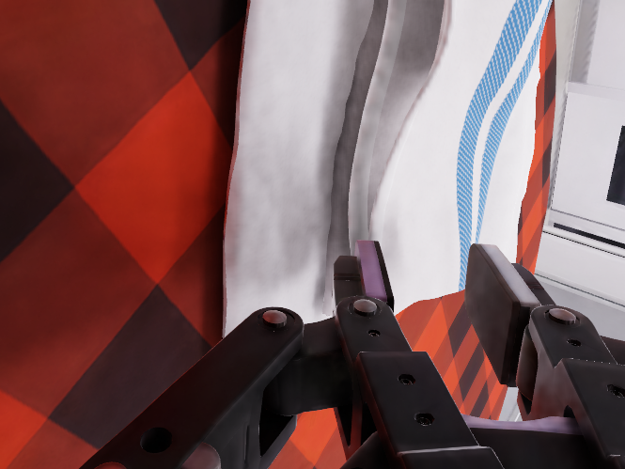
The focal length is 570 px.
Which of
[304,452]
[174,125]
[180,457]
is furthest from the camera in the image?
[304,452]

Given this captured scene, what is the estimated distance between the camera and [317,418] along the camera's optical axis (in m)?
0.262

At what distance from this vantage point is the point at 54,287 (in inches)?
4.94

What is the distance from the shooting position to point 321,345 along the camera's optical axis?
0.399 ft

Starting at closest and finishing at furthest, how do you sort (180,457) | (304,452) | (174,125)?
(180,457) < (174,125) < (304,452)

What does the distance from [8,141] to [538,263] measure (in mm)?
1895

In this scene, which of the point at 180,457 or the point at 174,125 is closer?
the point at 180,457

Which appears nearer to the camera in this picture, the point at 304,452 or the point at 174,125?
the point at 174,125

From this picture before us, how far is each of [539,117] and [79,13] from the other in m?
0.361

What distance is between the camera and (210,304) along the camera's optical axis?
0.569 feet

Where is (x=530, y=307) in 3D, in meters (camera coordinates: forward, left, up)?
(0.134, -0.049, -0.016)

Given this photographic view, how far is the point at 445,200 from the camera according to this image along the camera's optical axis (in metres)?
0.203

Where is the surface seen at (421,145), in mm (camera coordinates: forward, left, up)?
(184, -35, 29)

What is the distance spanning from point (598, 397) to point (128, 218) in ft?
0.337

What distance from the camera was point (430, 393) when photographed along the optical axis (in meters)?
0.095

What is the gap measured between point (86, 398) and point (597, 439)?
0.114 metres

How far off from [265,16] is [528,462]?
0.105 m

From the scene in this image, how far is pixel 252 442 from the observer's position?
0.358 ft

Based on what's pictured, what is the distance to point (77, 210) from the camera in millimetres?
123

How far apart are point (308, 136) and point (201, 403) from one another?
0.090 m

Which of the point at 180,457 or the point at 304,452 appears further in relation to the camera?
the point at 304,452

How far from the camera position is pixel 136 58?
0.121 metres

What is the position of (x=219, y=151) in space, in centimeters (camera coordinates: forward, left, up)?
(15.3, 2.6, 2.3)
